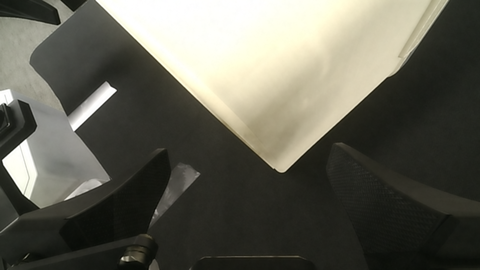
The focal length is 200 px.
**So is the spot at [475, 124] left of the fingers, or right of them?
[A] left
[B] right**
B

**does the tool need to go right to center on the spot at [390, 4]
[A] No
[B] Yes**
B

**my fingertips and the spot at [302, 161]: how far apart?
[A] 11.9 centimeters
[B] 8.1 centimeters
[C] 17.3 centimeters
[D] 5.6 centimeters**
C

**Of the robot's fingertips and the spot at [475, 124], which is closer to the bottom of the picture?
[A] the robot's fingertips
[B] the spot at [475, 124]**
A

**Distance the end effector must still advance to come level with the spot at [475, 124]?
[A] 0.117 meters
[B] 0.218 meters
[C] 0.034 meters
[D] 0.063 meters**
A

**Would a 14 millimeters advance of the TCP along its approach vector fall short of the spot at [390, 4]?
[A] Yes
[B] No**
A

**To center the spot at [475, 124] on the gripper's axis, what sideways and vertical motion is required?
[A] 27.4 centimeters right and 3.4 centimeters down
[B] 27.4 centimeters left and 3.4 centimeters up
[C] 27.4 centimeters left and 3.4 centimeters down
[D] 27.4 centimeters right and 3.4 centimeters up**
A

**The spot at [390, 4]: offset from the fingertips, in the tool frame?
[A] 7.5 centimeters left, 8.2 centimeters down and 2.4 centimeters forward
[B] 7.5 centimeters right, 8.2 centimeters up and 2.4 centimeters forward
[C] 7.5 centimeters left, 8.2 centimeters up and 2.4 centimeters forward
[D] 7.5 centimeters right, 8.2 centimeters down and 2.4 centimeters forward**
B

